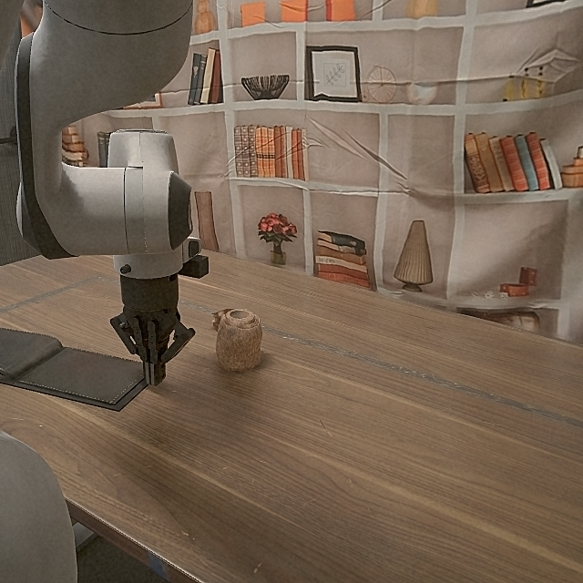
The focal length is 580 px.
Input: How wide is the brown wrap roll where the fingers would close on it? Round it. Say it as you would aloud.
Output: Seven centimetres
